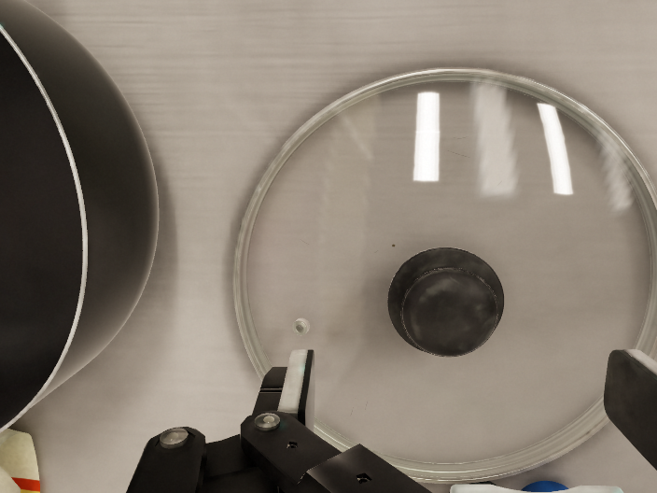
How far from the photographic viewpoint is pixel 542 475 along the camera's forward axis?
1.051 ft

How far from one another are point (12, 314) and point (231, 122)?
0.651 ft

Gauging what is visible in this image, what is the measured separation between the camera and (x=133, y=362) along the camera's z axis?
336mm

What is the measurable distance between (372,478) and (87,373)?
0.314 metres

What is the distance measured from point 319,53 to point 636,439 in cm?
23.6

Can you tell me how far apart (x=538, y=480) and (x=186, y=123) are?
310 millimetres

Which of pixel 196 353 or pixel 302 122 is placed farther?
pixel 196 353

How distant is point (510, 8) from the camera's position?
0.271 metres

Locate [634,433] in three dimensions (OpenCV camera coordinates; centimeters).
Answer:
(8.1, 4.9, 13.5)

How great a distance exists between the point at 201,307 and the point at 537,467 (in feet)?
0.770

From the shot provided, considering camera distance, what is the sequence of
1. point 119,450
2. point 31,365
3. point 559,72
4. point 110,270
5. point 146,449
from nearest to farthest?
point 146,449, point 110,270, point 559,72, point 31,365, point 119,450

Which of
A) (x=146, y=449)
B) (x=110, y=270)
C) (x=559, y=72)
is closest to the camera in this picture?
(x=146, y=449)

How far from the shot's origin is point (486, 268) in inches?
10.37

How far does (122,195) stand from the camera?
0.239 metres

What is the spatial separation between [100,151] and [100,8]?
12.2 cm

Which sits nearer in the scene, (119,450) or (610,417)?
(610,417)

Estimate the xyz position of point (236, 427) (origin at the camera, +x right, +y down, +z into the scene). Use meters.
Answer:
(-0.062, 0.121, 0.337)

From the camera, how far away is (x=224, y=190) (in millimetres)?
306

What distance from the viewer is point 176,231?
12.39 inches

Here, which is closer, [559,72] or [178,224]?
[559,72]

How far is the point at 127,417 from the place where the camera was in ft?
1.131

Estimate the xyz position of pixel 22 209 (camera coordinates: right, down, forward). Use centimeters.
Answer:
(-19.4, -2.3, 31.8)

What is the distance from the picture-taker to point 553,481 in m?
0.320
